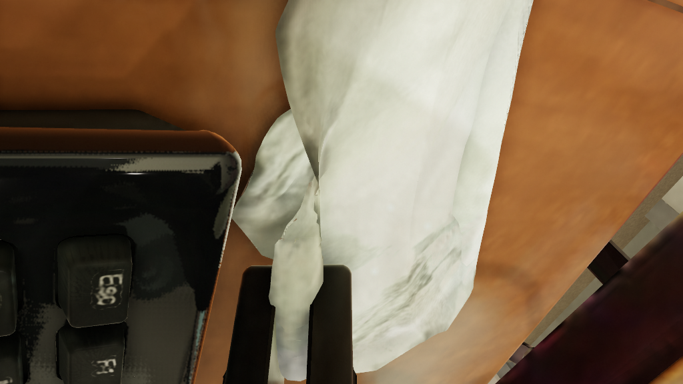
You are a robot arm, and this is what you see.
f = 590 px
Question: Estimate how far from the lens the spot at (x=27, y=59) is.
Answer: 0.087 meters.

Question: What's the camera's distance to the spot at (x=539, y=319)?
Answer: 0.244 meters.

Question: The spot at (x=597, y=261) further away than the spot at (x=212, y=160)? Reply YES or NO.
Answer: YES.

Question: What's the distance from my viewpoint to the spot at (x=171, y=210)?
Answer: 0.086 meters.

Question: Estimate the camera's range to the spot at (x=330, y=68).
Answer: 0.085 meters.

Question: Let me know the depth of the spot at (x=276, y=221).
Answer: 0.130 meters.

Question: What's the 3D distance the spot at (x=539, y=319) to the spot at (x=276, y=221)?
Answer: 0.156 meters.

